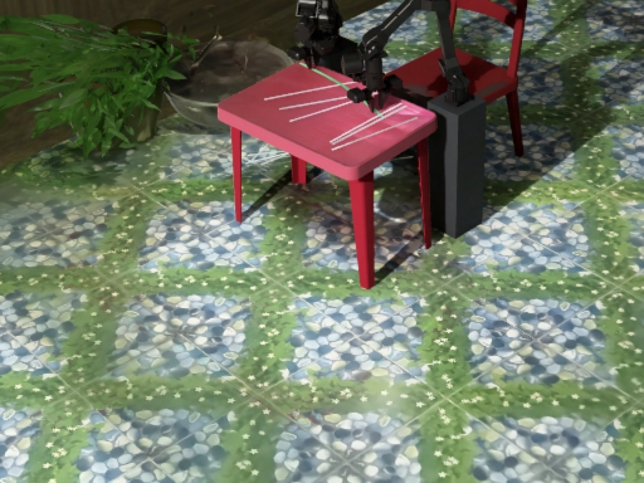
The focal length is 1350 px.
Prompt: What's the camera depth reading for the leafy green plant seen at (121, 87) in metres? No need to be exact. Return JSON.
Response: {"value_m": 5.1}

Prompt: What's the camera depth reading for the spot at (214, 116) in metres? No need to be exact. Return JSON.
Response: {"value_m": 5.3}

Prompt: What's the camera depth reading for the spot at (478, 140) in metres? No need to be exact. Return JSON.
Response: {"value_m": 4.6}

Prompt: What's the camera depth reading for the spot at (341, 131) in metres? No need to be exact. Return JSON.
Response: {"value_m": 4.4}

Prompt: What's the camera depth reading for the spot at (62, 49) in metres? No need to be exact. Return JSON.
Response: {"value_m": 5.1}

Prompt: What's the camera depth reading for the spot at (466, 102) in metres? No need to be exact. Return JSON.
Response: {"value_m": 4.5}

